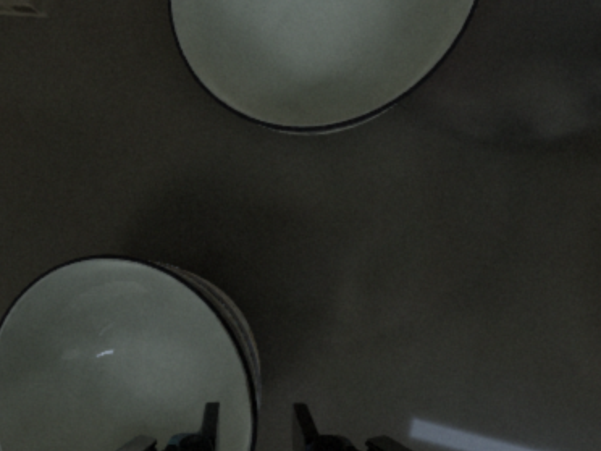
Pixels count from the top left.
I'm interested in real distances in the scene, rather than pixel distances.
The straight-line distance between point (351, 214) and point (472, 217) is 7.3 cm.
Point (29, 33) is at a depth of 30.4 cm.
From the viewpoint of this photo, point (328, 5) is 28.3 cm away.
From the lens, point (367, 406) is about 27.5 cm away.
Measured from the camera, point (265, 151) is 28.7 cm away.
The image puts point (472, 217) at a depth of 27.7 cm.
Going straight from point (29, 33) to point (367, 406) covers 38.1 cm.
